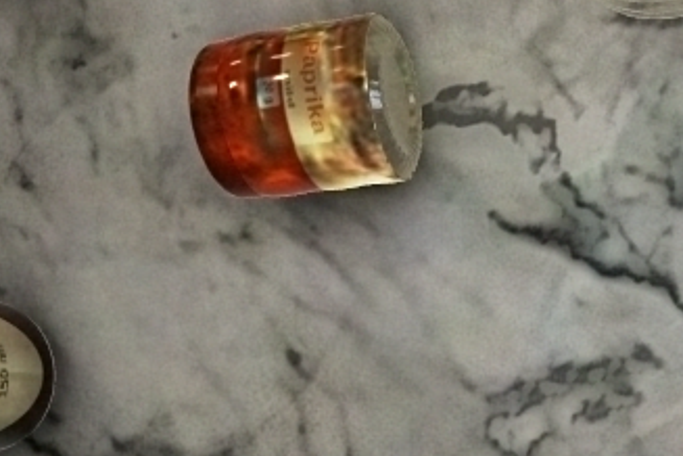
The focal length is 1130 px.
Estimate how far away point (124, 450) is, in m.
0.355
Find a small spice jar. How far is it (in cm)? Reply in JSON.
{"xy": [308, 99], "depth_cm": 29.1}
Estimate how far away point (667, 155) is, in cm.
31.5
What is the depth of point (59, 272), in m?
0.359
